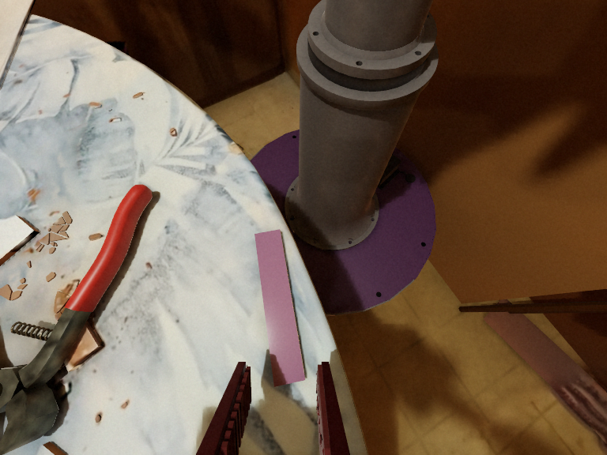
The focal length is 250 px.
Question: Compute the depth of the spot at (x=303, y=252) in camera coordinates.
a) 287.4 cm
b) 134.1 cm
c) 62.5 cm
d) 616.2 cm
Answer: c)

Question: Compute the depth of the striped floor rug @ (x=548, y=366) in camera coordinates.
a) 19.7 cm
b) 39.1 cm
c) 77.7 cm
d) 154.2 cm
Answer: c)

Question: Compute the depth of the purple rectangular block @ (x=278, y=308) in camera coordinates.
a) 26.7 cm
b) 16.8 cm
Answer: b)

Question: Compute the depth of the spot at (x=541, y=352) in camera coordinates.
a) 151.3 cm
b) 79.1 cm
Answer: b)

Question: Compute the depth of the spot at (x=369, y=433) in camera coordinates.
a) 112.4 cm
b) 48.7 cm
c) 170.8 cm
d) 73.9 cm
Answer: d)

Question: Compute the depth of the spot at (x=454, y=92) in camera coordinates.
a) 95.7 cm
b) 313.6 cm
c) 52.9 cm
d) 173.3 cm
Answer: c)

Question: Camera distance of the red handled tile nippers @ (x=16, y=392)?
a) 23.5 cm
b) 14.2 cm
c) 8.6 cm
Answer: b)

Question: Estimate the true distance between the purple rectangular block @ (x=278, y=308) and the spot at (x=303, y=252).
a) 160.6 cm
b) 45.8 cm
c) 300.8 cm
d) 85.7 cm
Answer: b)

